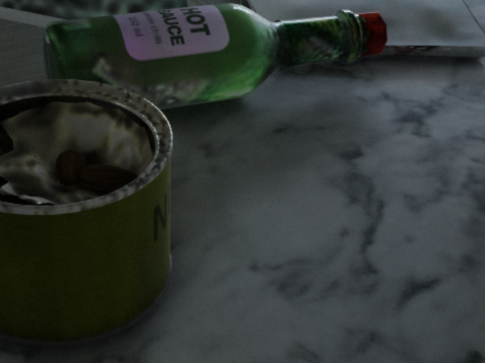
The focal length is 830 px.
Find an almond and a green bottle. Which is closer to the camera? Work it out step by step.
Almond: at (107, 173), depth ≈ 30.6 cm
Green bottle: at (84, 48), depth ≈ 38.5 cm
Depths: 30.6 < 38.5
Closer to the camera: almond
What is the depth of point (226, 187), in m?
0.379
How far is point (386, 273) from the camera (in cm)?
33.8
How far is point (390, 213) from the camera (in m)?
0.371
